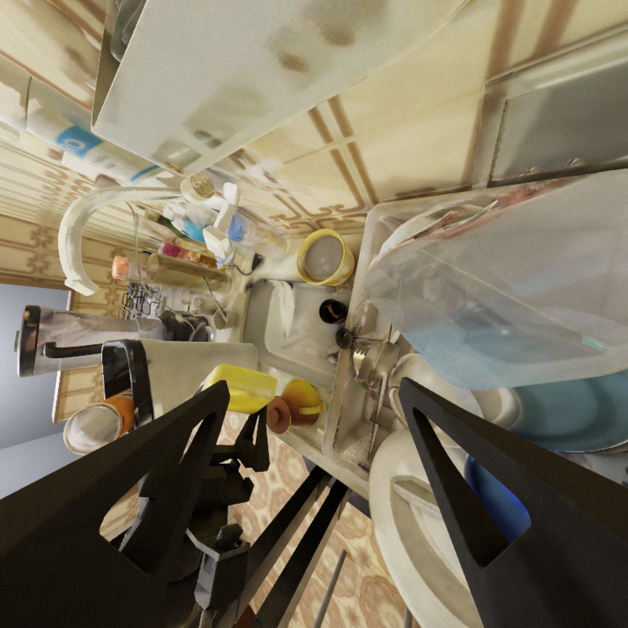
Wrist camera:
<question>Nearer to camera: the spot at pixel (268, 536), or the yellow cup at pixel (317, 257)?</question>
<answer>The yellow cup at pixel (317, 257).</answer>
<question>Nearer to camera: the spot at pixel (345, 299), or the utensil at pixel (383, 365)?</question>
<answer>The utensil at pixel (383, 365).</answer>
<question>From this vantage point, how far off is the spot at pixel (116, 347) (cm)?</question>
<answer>41.7 centimeters.</answer>
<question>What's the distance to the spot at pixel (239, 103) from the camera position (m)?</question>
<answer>0.101 meters.</answer>
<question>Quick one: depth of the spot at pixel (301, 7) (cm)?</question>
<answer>6.5 centimeters.</answer>
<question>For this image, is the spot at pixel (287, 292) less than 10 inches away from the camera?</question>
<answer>No.</answer>
